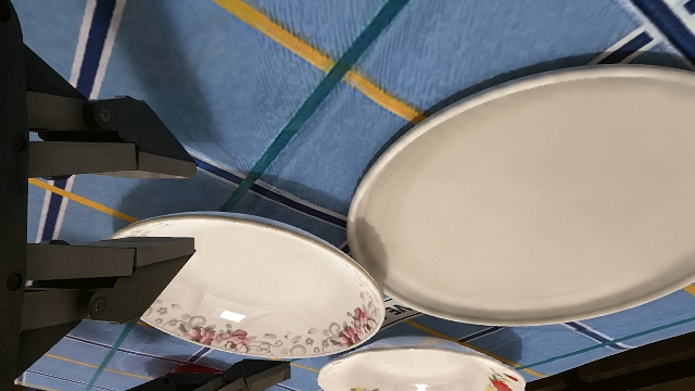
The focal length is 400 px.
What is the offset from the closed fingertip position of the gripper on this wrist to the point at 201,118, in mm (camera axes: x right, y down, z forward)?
(9, -39, 18)

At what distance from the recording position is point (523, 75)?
6.06 inches

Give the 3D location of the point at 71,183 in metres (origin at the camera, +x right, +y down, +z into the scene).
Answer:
(-0.151, -0.007, 0.217)

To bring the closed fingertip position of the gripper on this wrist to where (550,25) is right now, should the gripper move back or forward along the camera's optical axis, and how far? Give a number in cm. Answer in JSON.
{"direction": "back", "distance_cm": 2.1}

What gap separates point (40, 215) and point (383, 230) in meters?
0.210

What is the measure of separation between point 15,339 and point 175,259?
7.6 centimetres

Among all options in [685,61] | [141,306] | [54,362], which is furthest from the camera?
[54,362]

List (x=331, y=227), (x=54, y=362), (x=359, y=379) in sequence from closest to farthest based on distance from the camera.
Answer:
(x=331, y=227), (x=359, y=379), (x=54, y=362)

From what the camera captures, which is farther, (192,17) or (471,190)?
(471,190)

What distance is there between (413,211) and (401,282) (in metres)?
0.076

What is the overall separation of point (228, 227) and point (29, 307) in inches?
5.54

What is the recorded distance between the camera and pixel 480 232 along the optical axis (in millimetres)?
226

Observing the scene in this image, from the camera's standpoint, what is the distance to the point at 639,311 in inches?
11.18

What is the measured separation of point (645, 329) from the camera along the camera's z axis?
0.303 meters

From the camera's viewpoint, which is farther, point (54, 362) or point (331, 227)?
point (54, 362)

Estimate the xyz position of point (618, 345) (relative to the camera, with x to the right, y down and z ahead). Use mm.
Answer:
(223, 124, 326)

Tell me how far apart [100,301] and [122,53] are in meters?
0.100

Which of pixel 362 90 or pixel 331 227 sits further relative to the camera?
pixel 331 227

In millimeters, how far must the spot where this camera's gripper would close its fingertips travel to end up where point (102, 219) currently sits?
111

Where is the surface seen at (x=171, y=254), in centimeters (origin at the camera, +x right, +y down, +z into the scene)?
(-6.3, 2.1, 14.1)

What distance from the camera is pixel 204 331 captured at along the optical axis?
0.304 meters

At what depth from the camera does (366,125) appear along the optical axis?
175 mm

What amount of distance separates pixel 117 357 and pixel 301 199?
35.6cm

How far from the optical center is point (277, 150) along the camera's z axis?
188 millimetres

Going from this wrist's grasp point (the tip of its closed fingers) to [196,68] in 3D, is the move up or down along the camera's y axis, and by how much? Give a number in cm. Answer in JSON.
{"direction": "up", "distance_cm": 5.6}

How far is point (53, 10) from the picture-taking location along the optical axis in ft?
0.476

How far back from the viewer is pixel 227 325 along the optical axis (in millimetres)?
308
